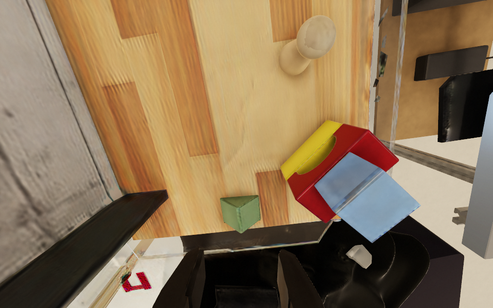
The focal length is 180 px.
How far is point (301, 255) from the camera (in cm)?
28.6
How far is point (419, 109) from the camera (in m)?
0.505
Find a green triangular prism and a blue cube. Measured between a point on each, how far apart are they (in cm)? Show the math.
Green triangular prism: at (234, 211), depth ≈ 17.0 cm
Blue cube: at (365, 197), depth ≈ 8.3 cm
Difference across the image ≈ 7.5 cm
Depth difference = 17.0 - 8.3 = 8.7 cm
Total distance = √(difference across the image² + depth difference²) = √(7.5² + 8.7²) = 11.5 cm
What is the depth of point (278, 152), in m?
0.169
